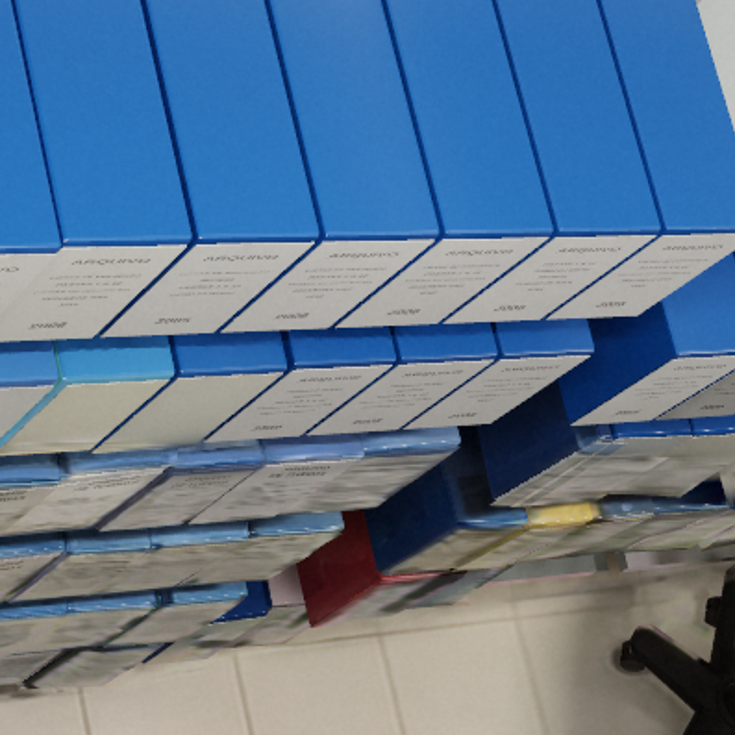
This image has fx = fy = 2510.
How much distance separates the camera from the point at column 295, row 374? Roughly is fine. The distance from the camera to the point at column 295, row 374 is 2.8 meters.
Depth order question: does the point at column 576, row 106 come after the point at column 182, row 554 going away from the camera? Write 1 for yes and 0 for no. 0
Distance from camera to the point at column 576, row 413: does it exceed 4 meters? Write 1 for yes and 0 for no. 0
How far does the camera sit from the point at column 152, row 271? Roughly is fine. The estimated depth of the point at column 152, row 271 from the camera is 2.4 meters.
